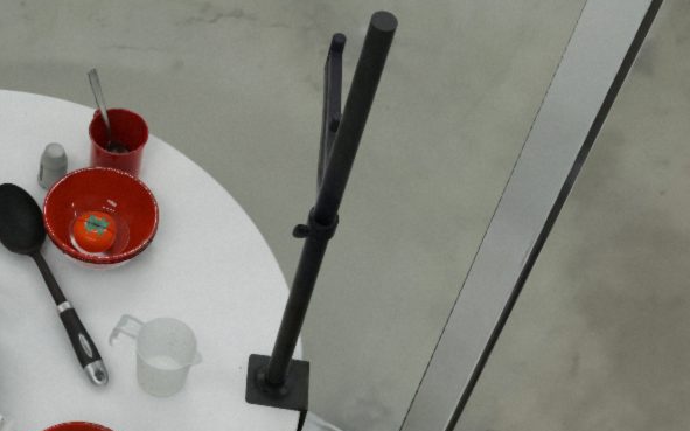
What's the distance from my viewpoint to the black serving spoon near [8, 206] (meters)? 2.20 m
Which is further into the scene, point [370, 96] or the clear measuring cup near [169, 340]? The clear measuring cup near [169, 340]
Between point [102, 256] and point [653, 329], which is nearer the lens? Point [102, 256]
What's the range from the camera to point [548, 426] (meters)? 3.04 m
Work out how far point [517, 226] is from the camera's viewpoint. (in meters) 2.17 m
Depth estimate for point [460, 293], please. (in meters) 2.33 m
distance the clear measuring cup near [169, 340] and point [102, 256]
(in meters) 0.18 m
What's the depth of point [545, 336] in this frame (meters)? 3.17 m
